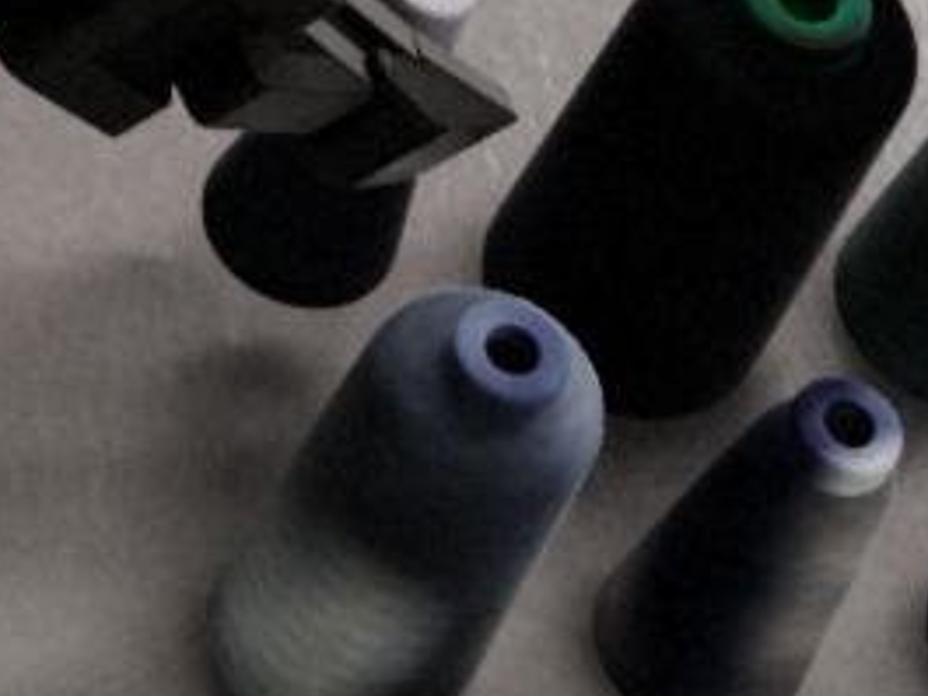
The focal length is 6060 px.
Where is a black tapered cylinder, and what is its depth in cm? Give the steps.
Location: (772, 117)
Opposite edges: (581, 84), (826, 243)
Apparent size = √((826 - 581)² + (243 - 84)²) = 292 px
Physical size ≈ 6.0 cm
Distance from the camera = focal length × physical size / apparent size = 6060 × 6.0 / 292 = 124.5 cm
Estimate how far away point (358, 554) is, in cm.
116.3
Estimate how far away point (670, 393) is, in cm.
127.7
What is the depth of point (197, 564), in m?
1.231
